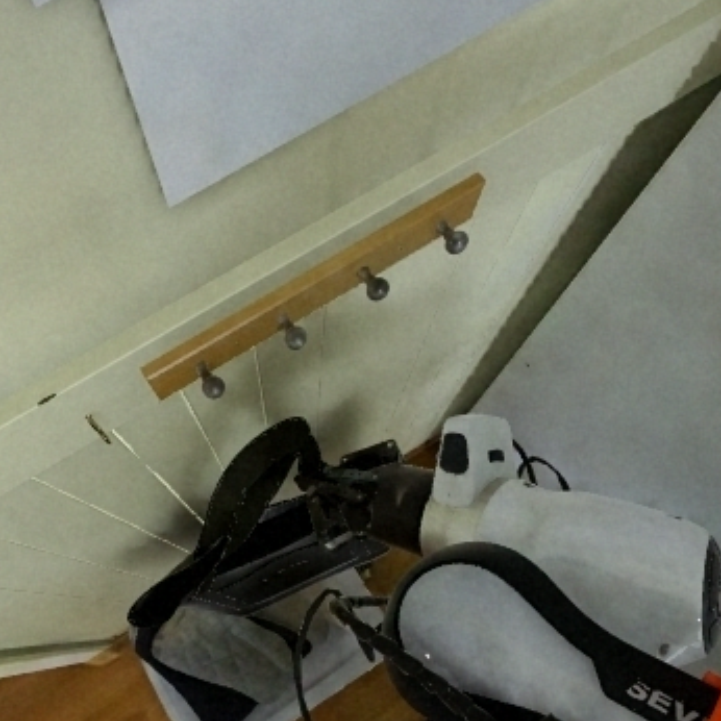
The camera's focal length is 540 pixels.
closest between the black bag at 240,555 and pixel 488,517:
Pixel 488,517.
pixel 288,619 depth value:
1215 millimeters.
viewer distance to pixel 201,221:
359 millimeters.
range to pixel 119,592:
948 millimeters.
